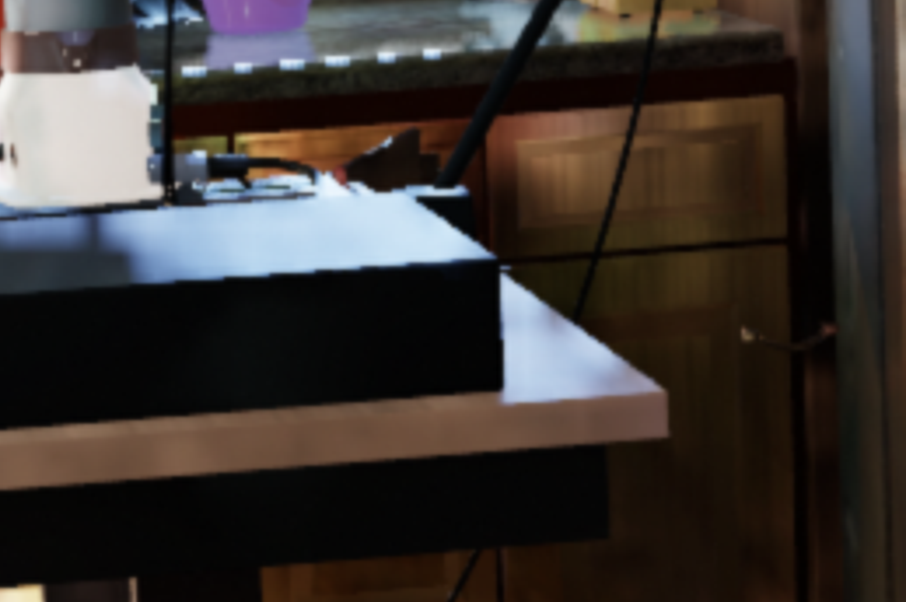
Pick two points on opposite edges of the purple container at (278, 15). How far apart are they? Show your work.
Actual size ≈ 10.4 cm
Edge pixels: (206, 14), (307, 5)
Apparent size = √((307 − 206)² + (14 − 5)²) = 101 px
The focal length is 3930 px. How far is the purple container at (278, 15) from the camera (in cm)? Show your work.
Distance = focal length × actual size ÷ apparent size = 3930 × 10.4 ÷ 101 = 404.7 cm
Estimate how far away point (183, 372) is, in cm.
256.7
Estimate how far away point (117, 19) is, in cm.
335.6
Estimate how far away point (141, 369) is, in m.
2.56
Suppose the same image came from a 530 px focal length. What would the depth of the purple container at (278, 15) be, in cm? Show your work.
Distance = focal length × actual size ÷ apparent size = 530 × 10.4 ÷ 101 = 54.6 cm
